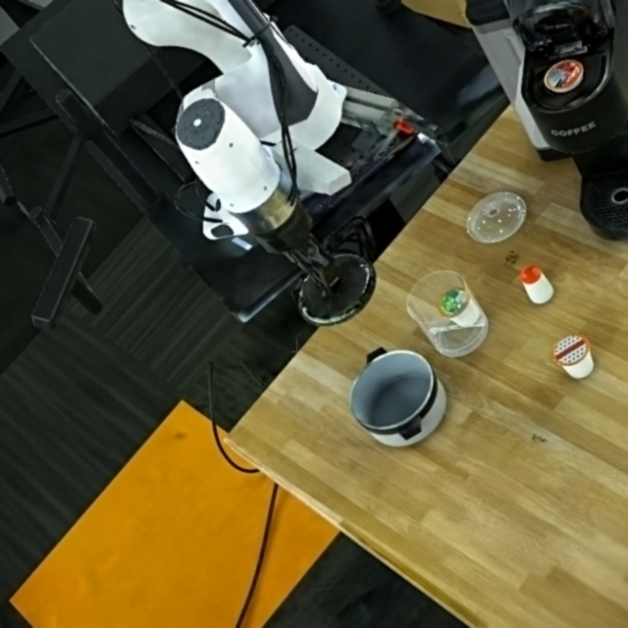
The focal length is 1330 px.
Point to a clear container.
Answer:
(460, 330)

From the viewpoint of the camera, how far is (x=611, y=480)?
1656 mm

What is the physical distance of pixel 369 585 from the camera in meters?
2.621

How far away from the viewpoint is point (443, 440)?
5.941 ft

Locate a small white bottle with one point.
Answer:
[534, 289]

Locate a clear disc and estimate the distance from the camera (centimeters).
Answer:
(493, 215), 196.4 centimeters

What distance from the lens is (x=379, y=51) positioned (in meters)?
2.342

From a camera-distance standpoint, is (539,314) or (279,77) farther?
(539,314)

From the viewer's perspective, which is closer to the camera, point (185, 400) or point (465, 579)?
point (465, 579)

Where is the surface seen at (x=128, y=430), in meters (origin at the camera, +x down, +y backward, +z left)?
(0.278, -3.183, 0.445)

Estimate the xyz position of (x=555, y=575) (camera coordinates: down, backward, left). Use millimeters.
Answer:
(318, -1618, -294)

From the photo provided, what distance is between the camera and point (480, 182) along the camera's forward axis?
205.7 cm

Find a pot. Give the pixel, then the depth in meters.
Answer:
(412, 399), 1.871 meters

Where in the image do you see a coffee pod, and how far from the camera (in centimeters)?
(576, 353), 173.5 centimeters

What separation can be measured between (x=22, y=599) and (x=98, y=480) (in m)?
0.319

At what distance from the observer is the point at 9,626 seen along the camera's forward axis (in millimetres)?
3000

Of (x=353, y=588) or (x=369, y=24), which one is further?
(x=353, y=588)

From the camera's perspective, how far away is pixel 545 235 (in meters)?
1.935

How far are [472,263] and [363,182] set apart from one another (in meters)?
0.285

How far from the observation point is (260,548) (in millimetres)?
2797

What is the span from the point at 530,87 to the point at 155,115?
1.006m

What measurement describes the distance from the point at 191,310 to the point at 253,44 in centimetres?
171.5
